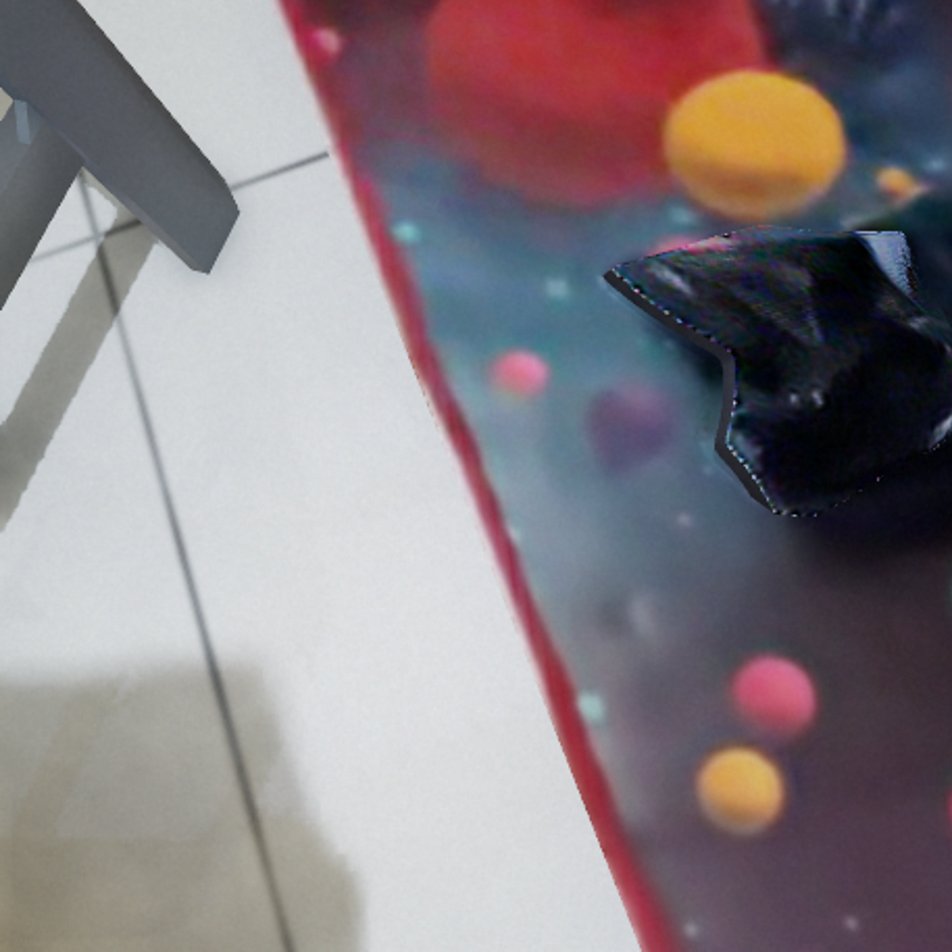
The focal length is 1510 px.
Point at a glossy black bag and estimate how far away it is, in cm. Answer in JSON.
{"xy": [809, 373], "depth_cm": 55.2}
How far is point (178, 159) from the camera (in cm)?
62.7
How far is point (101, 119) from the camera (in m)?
0.574
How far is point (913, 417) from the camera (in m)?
0.562
